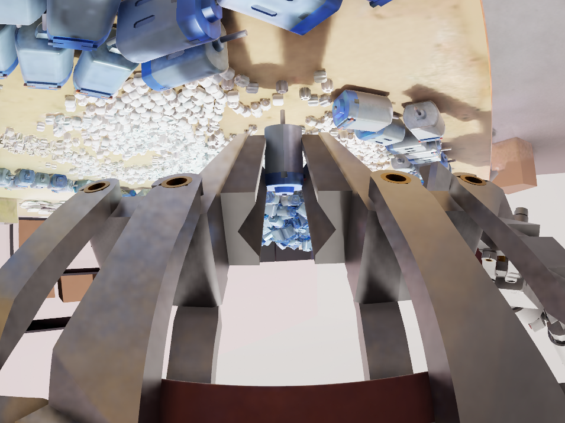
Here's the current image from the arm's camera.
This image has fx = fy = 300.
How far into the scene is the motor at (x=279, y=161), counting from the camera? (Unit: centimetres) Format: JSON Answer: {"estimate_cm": 10.9}
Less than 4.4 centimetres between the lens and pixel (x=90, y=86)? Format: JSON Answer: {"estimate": false}
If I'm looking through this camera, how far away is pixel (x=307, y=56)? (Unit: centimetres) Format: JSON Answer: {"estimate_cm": 10.0}
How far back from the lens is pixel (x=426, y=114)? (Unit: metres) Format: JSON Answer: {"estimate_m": 0.132}
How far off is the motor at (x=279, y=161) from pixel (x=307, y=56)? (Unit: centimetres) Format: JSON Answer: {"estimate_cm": 4.2}
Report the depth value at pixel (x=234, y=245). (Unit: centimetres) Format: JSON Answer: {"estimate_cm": 6.9}
